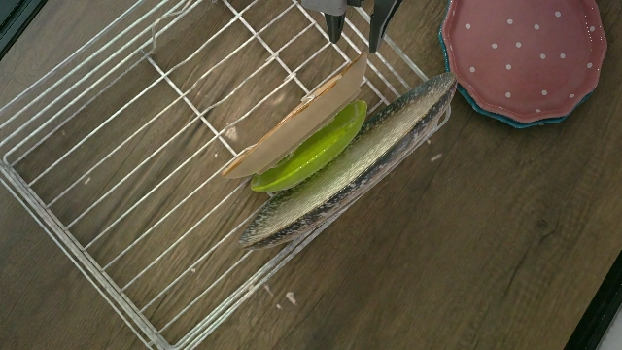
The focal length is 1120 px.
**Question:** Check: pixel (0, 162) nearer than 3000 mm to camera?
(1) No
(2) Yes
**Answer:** 2

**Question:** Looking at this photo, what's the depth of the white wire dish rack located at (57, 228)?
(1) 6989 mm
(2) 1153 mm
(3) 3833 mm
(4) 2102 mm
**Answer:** 2

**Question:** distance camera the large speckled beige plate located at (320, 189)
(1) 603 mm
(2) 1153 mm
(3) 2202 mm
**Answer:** 2

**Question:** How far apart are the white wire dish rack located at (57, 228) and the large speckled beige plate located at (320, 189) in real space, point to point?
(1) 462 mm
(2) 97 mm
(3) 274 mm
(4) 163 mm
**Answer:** 3

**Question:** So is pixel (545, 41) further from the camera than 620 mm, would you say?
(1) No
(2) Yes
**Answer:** 2

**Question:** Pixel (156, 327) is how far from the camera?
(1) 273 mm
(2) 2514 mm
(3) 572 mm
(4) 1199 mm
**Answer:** 4

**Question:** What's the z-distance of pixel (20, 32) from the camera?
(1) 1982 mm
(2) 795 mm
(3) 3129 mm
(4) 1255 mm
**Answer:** 4

